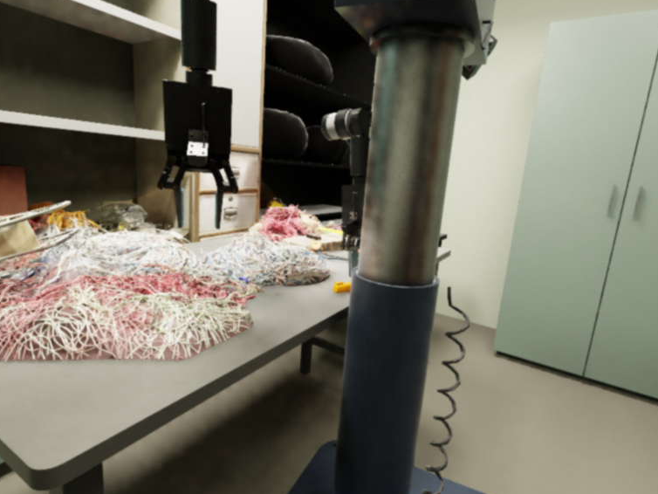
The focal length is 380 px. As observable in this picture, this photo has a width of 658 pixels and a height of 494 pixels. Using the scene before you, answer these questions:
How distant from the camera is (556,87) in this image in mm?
1879

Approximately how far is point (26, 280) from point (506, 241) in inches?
100.26

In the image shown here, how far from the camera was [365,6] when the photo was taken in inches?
19.47

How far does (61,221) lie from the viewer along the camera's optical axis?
1.309m

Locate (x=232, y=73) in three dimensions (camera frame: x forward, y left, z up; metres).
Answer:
(1.634, 0.417, 0.750)

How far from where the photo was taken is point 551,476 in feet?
4.415

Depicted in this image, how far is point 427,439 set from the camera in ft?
4.886

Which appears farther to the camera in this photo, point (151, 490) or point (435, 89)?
point (151, 490)

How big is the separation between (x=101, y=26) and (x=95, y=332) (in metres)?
1.437

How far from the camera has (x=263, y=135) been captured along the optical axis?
205.1 cm

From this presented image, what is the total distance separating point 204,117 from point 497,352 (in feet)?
7.355

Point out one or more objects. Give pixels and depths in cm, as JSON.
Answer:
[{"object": "tangled wire coil", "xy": [295, 257], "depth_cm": 103.0}]

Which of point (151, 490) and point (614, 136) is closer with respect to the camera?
point (151, 490)

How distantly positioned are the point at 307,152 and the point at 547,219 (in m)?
1.498

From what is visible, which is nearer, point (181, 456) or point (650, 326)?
point (181, 456)

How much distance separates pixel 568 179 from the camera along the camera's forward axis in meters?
1.902

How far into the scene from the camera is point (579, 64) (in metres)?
1.815

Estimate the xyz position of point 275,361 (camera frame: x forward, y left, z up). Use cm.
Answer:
(198.8, 28.2, -60.4)
